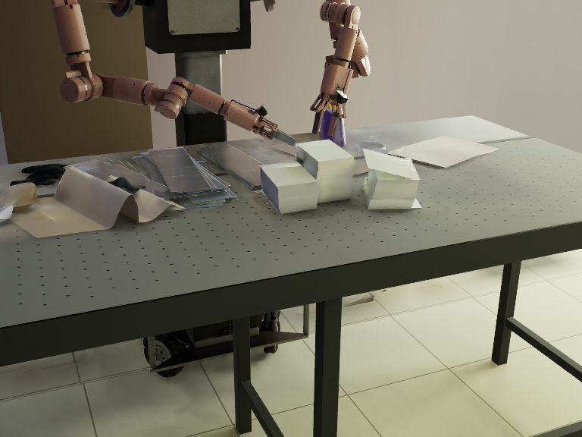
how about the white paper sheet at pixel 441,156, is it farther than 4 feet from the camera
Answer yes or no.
yes
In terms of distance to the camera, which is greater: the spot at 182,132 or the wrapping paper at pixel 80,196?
the spot at 182,132
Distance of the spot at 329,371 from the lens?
4.7 feet
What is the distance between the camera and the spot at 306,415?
7.3 feet
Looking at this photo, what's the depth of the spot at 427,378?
7.9 feet
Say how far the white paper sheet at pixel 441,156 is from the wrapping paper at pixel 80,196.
3.3 feet
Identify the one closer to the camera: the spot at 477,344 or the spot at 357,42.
the spot at 357,42
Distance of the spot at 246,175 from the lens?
5.9 feet
